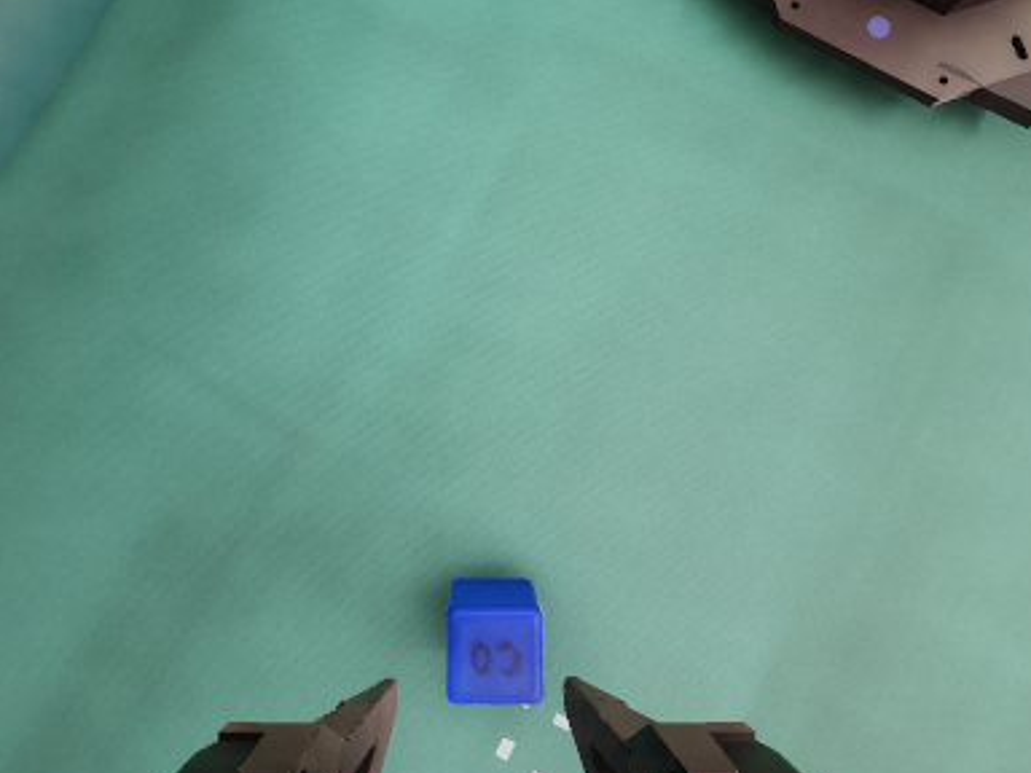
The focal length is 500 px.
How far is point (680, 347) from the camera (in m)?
0.256
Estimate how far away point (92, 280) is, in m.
0.264
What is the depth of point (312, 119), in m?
0.271
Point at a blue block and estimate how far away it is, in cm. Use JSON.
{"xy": [487, 669], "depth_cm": 20.4}
